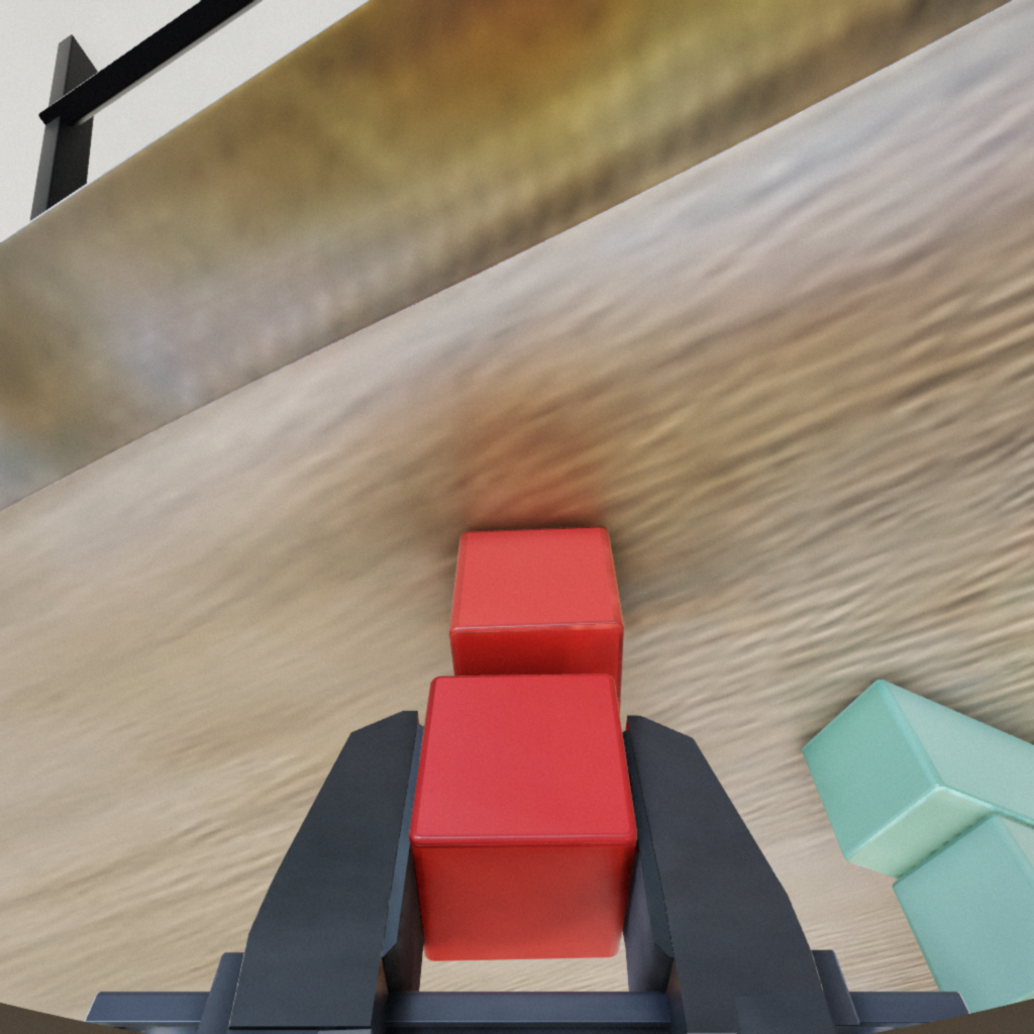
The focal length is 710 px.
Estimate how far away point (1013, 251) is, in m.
0.114
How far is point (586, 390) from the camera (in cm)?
12.6
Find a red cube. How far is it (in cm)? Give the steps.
Pixel: (545, 781)
Edge pixels: (411, 818), (634, 815)
Span in the image = √((634 − 411)² + (818 − 815)²) = 223 px
Actual span ≈ 2.9 cm
Distance from the camera = focal length × actual span / span in the image = 710 × 2.9 / 223 = 9.2 cm
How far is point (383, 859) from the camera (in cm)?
8.9
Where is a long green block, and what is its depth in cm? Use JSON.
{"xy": [892, 779], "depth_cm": 15.0}
